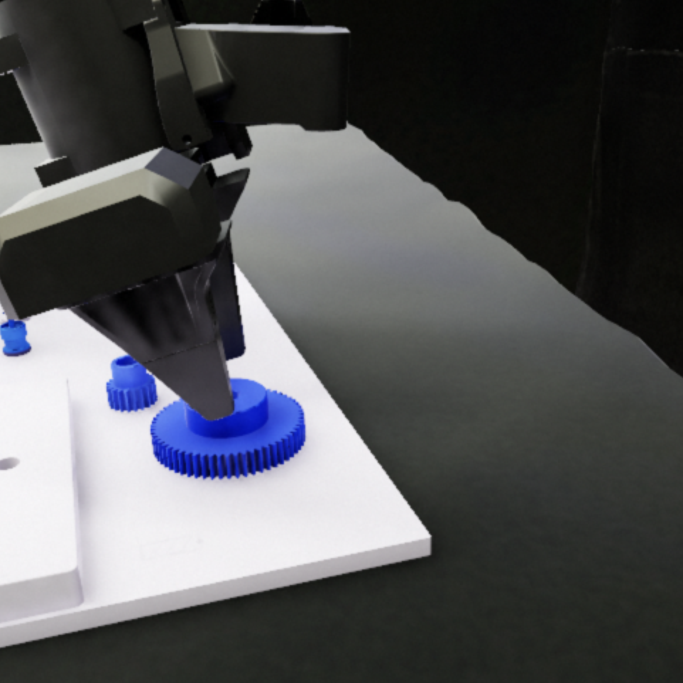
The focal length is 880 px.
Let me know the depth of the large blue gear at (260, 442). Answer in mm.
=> 335 millimeters
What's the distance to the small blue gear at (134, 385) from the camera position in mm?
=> 385 millimeters
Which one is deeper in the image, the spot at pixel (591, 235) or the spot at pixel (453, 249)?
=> the spot at pixel (591, 235)
